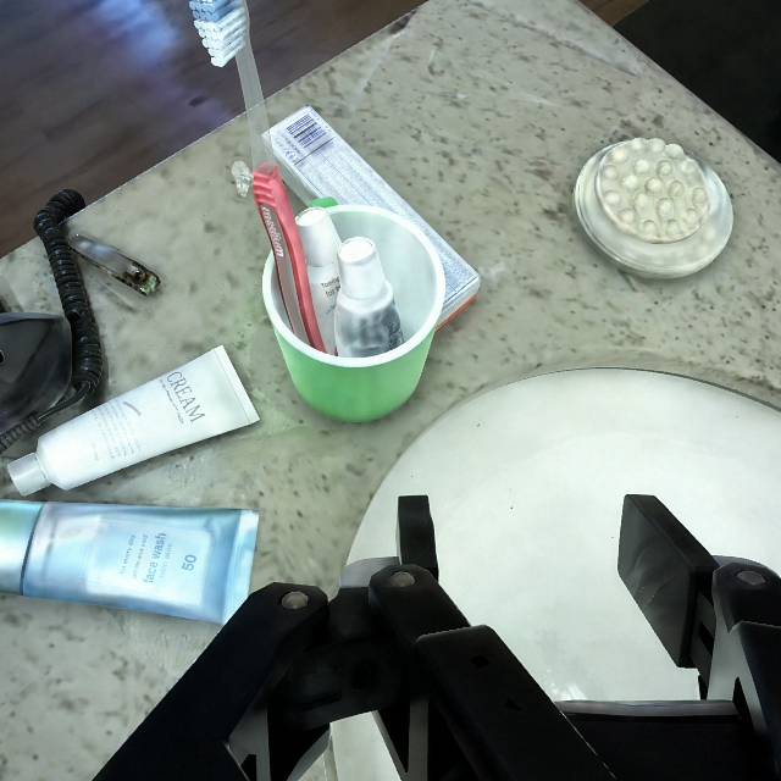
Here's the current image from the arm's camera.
For the gripper to line up with the toothbrush at (x=222, y=39), what vertical move in the gripper's frame is needed in cm? Leave out the unit. Count up as positive. -> 12.5
From the end effector's own viewpoint, up or down to point at the metal nail clipper at (x=111, y=258)? -> up
For alignment with the toothbrush at (x=222, y=39), what lateral step should the arm take in cm? Leave out the unit. Use signs: + is right. -> -8.2
How big a vertical shift, in the end effector's frame, aims the gripper at the light blue tube at (x=203, y=583) in cm? Leave out the unit. Count up as positive. -> -9.2
